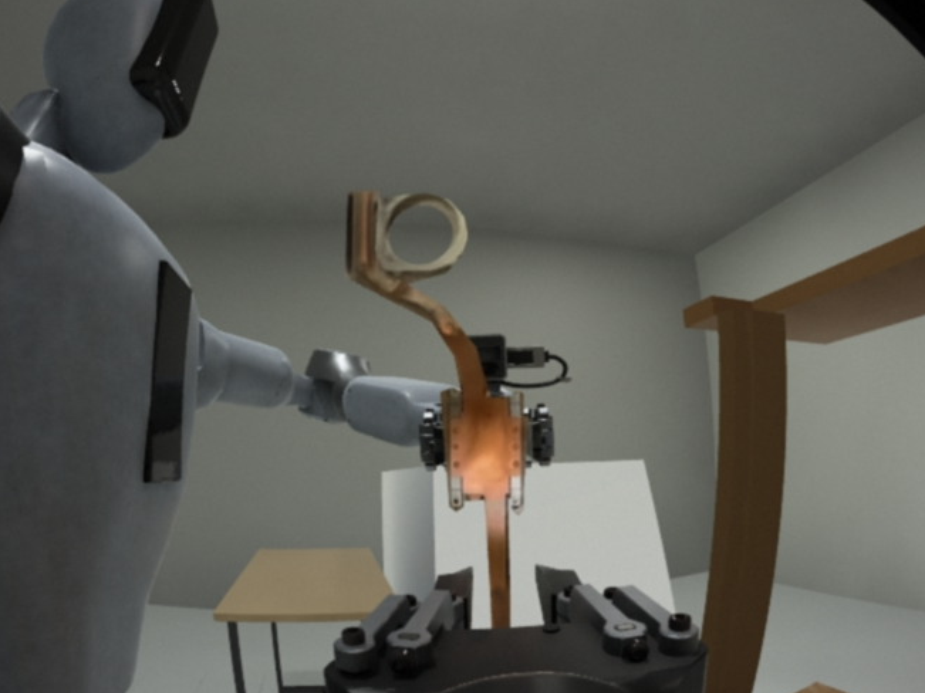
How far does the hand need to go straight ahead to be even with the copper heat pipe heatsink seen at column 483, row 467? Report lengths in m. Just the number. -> 0.012
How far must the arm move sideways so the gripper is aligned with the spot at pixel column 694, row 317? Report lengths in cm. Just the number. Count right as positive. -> 18.2
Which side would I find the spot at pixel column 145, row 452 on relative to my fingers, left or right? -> left
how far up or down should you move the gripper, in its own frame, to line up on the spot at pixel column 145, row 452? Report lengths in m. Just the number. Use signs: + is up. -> 0.047
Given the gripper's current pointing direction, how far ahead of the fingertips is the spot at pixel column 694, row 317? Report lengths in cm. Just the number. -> 20.8
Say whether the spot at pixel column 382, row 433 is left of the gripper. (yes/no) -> Yes
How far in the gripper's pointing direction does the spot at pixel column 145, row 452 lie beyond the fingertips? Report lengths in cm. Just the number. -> 3.1
